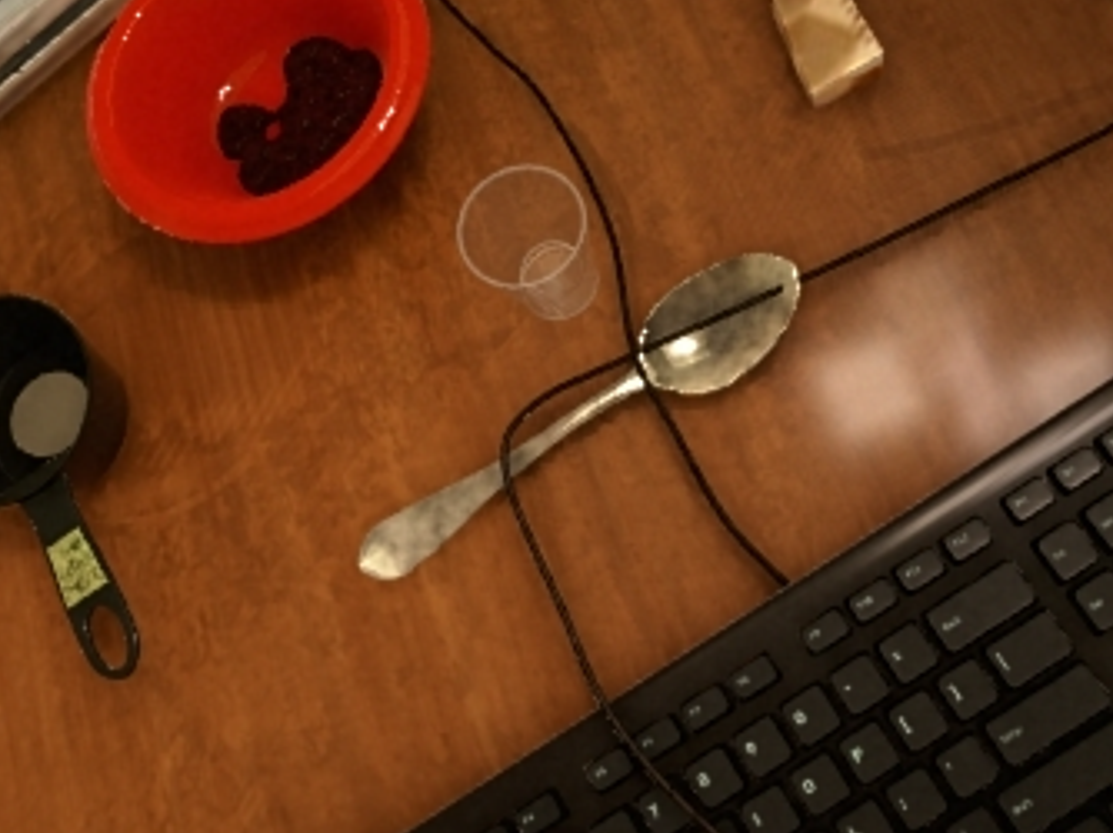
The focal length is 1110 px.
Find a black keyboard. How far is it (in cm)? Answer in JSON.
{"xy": [1078, 594], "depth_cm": 36.2}
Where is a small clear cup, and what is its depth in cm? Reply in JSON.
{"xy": [548, 221], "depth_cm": 43.0}
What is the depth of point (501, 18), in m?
0.49
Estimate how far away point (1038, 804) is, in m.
0.35
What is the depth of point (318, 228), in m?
0.48
